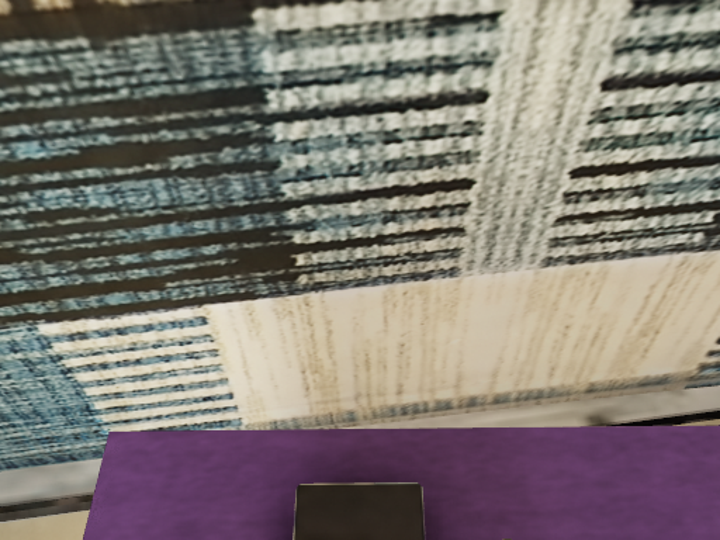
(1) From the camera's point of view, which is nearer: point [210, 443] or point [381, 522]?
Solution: Point [381, 522].
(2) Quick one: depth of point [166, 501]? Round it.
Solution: 0.16 m.
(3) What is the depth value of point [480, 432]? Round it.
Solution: 0.16 m.
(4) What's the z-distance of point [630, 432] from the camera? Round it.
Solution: 0.16 m.
